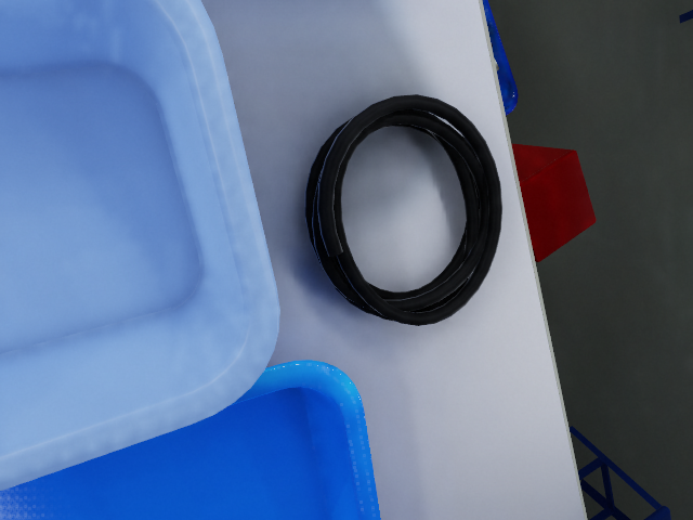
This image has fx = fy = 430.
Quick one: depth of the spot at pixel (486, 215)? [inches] 7.5
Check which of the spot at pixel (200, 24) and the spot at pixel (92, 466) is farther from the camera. spot at pixel (92, 466)
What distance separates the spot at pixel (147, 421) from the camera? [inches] 4.6
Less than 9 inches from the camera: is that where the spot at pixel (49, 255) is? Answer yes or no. yes
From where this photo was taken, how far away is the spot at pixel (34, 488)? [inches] 6.3
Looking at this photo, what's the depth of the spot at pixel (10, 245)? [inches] 5.7
